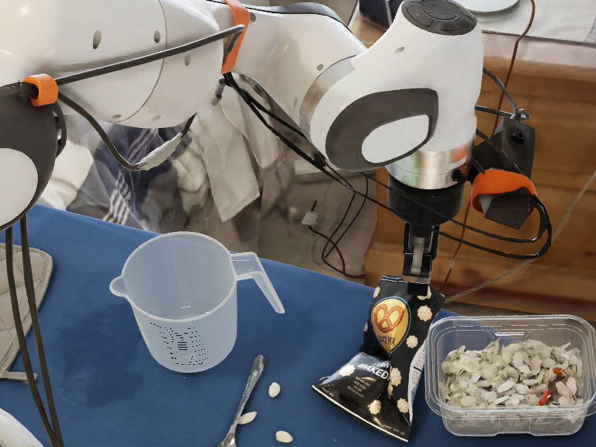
The distance from the camera to the silver spoon at (253, 378) is 1.60 m.
Measured point to point, the translucent plastic jug at (187, 310) and the pumpkin seeds at (521, 361) are 0.41 m apart.
Comparing how far the spot at (116, 233) and the pumpkin seeds at (521, 361) are from the camera, the nearer is the pumpkin seeds at (521, 361).
The front-to-back separation from the black snack bag at (391, 389) back to the spot at (375, 4) is 0.96 m.
The range from the camera to the translucent plastic jug at (187, 310) is 1.68 m.
